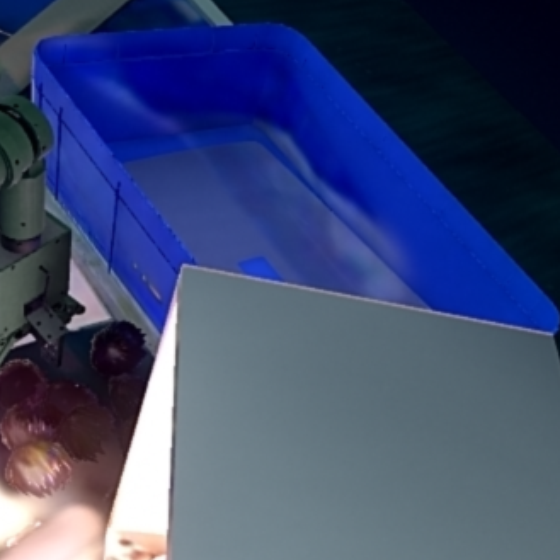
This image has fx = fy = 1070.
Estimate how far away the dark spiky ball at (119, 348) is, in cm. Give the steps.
Physical size ≈ 5.4 cm
Opposite edges: (92, 348), (140, 348)
Size in the image = 140 - 92 = 48 px
Distance from the camera = focal length · physical size / size in the image = 1070 · 5.4 / 48 = 120.4 cm
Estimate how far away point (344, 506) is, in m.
0.74
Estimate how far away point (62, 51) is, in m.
1.38
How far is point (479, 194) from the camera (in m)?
1.77
